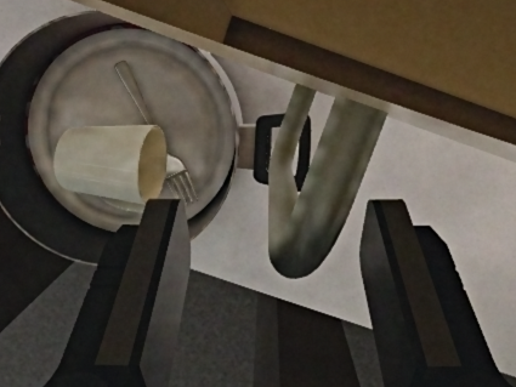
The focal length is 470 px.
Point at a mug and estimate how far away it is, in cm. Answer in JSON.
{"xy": [124, 163], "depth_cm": 43.4}
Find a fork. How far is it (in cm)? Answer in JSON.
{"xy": [123, 67], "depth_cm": 49.9}
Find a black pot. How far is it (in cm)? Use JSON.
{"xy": [7, 147], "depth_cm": 48.4}
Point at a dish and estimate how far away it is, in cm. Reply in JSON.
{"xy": [28, 104], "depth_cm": 51.3}
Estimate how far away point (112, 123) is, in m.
0.51
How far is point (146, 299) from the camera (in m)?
0.08
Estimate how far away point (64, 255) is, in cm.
45.4
